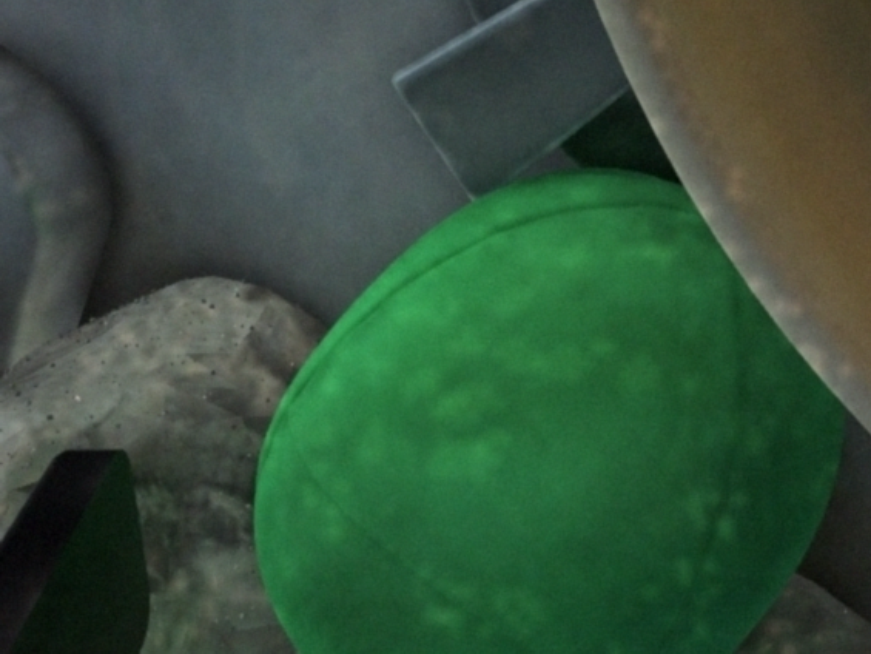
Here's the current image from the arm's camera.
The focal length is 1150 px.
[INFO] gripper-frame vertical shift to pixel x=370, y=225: Up: 0.2 in.
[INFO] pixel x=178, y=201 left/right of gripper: Left.
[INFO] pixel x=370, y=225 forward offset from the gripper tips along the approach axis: 2.1 in.
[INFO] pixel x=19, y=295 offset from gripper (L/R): Left: 3.2 in.
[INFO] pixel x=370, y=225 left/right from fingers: Left: 1.0 in.
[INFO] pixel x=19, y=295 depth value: 7.2 in.
